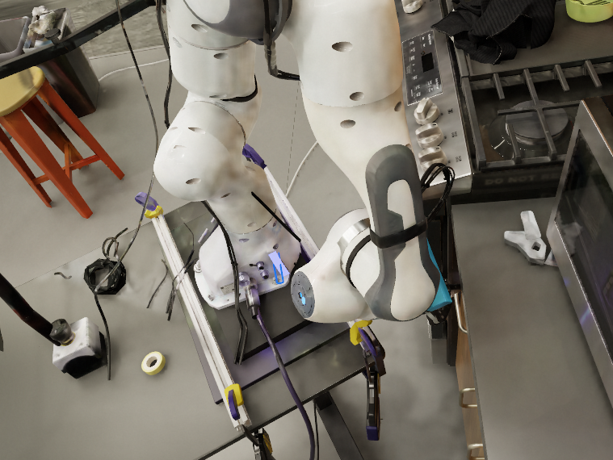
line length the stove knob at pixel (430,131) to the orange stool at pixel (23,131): 187 centimetres.
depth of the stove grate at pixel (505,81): 103 centimetres.
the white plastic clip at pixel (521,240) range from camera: 87 centimetres.
